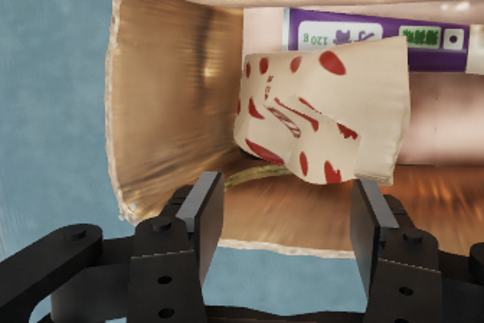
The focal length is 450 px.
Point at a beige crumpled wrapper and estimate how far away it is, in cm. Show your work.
Pixel: (324, 142)
Edges: (321, 49), (321, 184)
Size in pixels = 184 - 49 = 135 px
True size ≈ 7.5 cm
Distance = focal length × true size / size in pixels = 450 × 7.5 / 135 = 25.0 cm
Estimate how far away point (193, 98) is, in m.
0.29
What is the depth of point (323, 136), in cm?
25.9
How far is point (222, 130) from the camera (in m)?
0.34
